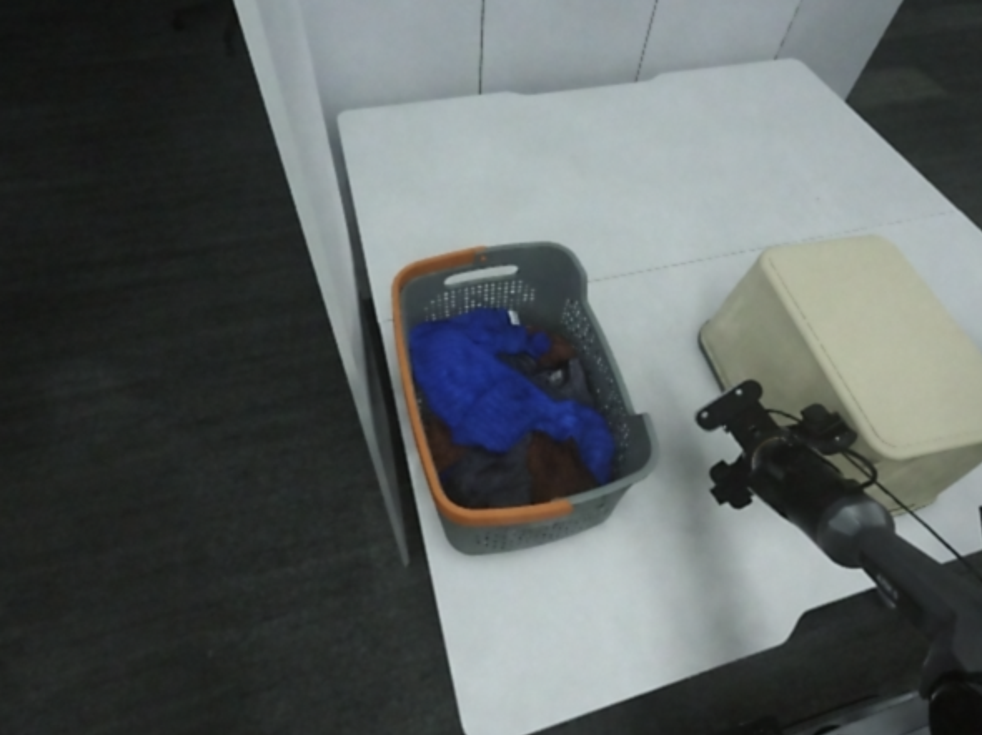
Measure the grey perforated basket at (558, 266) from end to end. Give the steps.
Physical size ≈ 40.1 cm
Endpoints: (471, 248), (567, 536)
Apparent size = √((567 - 471)² + (536 - 248)²) = 304 px
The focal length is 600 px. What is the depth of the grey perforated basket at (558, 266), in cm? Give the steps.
Depth = focal length · physical size / apparent size = 600 · 40.1 / 304 = 79.1 cm
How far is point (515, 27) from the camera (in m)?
1.346
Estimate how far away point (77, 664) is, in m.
1.308
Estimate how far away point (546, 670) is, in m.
0.705
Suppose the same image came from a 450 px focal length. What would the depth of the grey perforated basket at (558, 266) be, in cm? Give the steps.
Depth = focal length · physical size / apparent size = 450 · 40.1 / 304 = 59.4 cm
